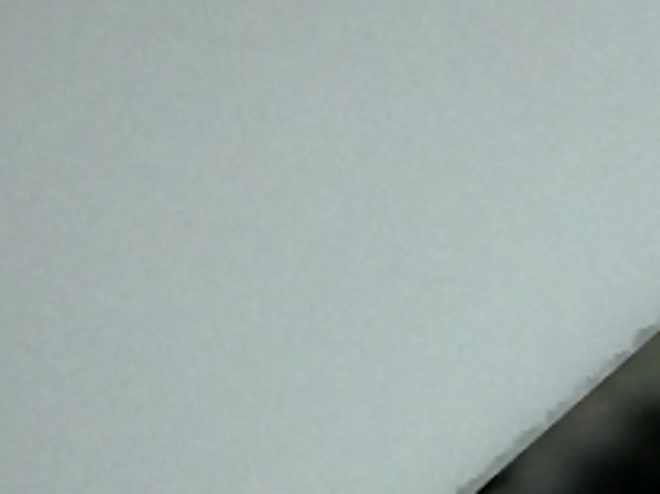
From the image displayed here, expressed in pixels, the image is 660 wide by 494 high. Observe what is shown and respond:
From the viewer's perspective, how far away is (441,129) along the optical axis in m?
0.37

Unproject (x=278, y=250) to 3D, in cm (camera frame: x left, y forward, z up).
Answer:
(0.4, 36.4, 0.0)

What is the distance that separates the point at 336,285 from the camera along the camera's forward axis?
0.36 m

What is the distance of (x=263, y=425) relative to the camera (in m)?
0.35

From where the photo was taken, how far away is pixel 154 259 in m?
0.36

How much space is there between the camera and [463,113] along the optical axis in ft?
1.23

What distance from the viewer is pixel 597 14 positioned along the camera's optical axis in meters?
0.38

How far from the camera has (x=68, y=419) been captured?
35.2cm

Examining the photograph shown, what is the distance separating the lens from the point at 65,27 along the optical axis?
0.39 metres

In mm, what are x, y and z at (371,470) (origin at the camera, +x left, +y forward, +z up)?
(-3, 345, -18)

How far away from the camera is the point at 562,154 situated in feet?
1.21

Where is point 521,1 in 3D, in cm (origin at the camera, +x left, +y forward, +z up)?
(-1.7, 38.3, 2.2)
